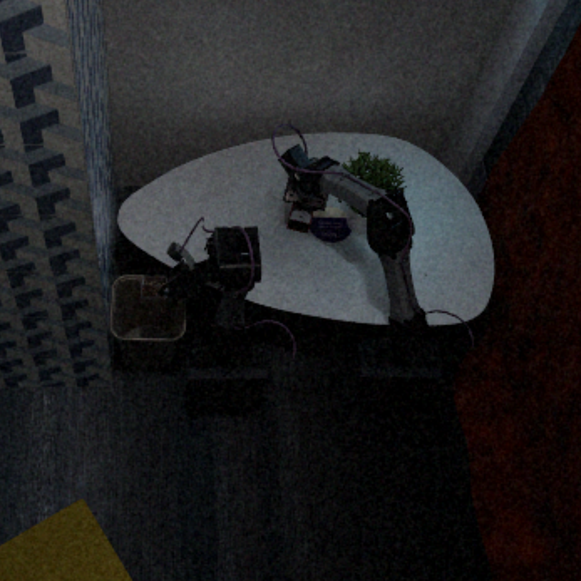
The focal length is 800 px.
What's the camera depth reading for the point at <516, 178>, in m? Just the number. -> 2.35
Please report the distance between the lens and the point at <27, 211>. Report lengths in m. Just the number. -> 1.60
From the camera, how far is the point at <375, 364>, in m? Just the number. -> 2.14
Which one is closer up, the point at <51, 273> or the point at <539, 372>? -> point at <51, 273>
Estimate how far from the lens the point at <193, 241> is. Report lengths in m. Just the number. -> 2.29
